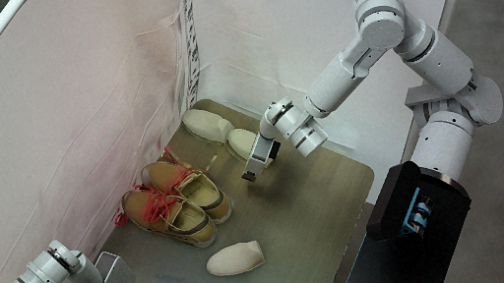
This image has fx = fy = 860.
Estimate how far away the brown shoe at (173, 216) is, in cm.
235.8
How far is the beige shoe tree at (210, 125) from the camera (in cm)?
252.6
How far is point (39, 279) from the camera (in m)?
1.54
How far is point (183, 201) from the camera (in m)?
2.23
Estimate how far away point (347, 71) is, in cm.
167.8
